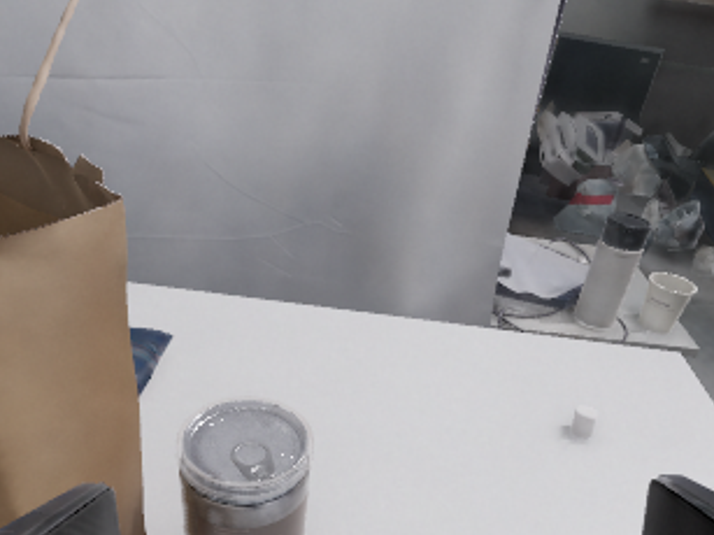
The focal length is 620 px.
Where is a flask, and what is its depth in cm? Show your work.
Position in the image: (605, 296)
Edge pixels: (591, 325), (632, 214)
Size in pixels = √((632 − 591)² + (325 − 214)²) = 118 px
Actual size ≈ 18.7 cm
Distance from the camera = focal length × actual size / size in pixels = 620 × 18.7 / 118 = 98.3 cm
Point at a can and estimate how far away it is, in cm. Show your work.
Position in the image: (247, 452)
Edge pixels: (181, 510), (306, 510)
Size in pixels = 306 − 181 = 125 px
Actual size ≈ 6.7 cm
Distance from the camera = focal length × actual size / size in pixels = 620 × 6.7 / 125 = 33.2 cm
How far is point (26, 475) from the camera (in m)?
0.235
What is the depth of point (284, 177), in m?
0.975
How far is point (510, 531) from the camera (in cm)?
45.7
